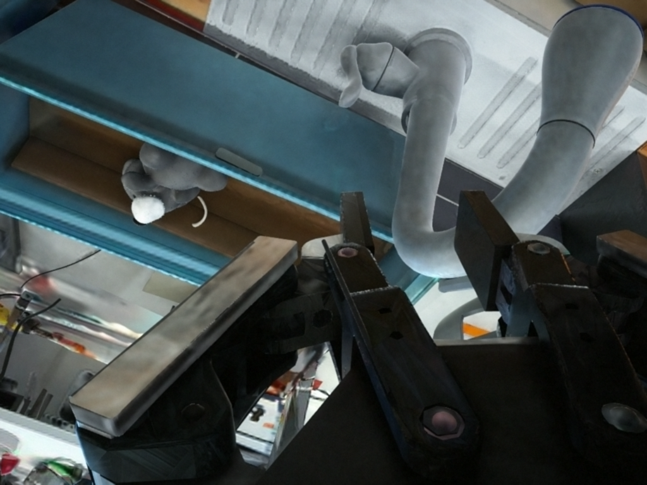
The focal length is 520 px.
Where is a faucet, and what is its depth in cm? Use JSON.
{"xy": [436, 64], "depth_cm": 33.3}
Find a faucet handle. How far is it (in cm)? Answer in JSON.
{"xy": [362, 63], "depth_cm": 32.8}
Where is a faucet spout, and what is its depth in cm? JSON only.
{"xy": [567, 130], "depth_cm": 18.6}
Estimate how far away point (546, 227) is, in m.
0.43
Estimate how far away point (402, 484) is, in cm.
7.2
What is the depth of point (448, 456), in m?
0.07
